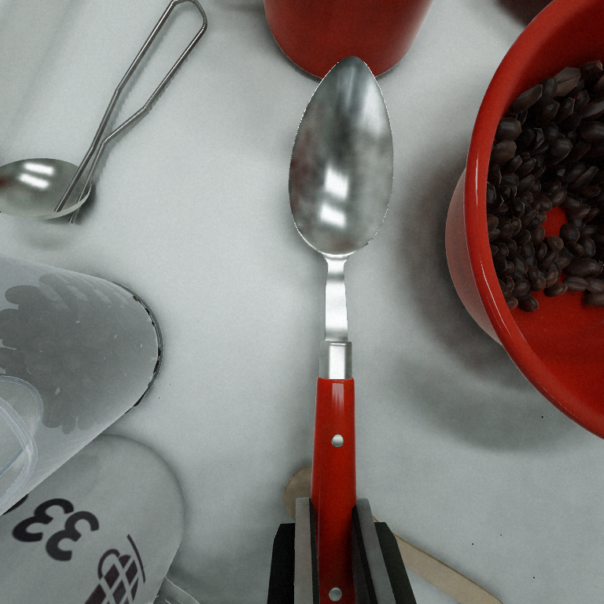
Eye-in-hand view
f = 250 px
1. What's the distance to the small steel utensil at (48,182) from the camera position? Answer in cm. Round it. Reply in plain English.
Roughly 12 centimeters.
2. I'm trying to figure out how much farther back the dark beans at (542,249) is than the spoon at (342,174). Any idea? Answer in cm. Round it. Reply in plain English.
That's about 2 centimeters.
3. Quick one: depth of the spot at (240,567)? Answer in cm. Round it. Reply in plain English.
13 centimeters or so.
